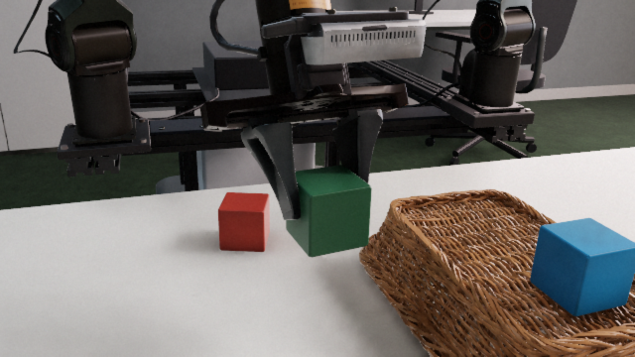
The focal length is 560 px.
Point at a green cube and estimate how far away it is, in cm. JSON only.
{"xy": [344, 203], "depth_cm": 40.1}
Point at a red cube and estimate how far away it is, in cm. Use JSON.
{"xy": [249, 216], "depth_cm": 59.4}
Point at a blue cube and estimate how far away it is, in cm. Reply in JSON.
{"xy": [590, 251], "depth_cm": 38.4}
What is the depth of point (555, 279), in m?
0.41
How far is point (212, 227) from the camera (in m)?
0.66
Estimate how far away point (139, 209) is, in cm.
70.4
